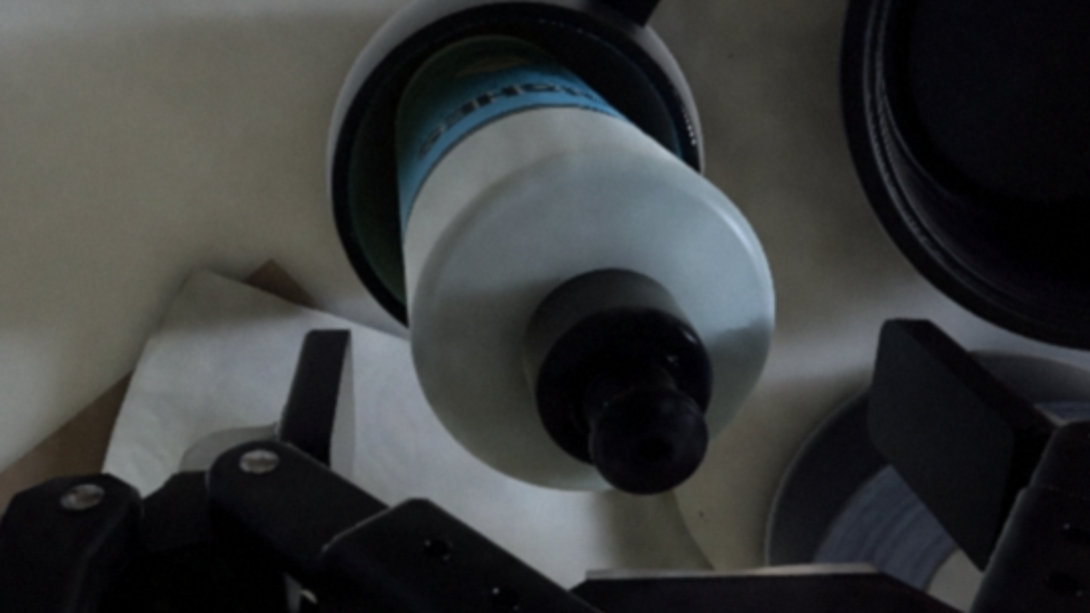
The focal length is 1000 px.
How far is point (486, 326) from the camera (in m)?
0.160
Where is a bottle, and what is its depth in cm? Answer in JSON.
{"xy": [522, 182], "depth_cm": 15.6}
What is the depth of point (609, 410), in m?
0.130
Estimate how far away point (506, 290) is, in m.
0.158
